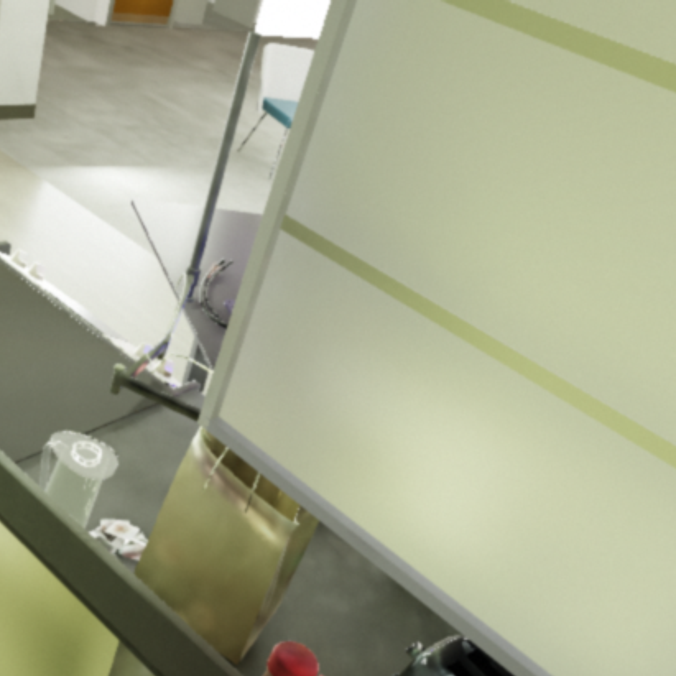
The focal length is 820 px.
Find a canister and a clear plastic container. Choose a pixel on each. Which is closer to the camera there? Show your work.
Canister: pixel (287, 666), depth ≈ 119.4 cm
Clear plastic container: pixel (79, 472), depth ≈ 140.4 cm
Depths: 119.4 < 140.4
Closer: canister
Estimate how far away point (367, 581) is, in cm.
163.4
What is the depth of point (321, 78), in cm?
85.6
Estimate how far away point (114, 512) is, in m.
1.604
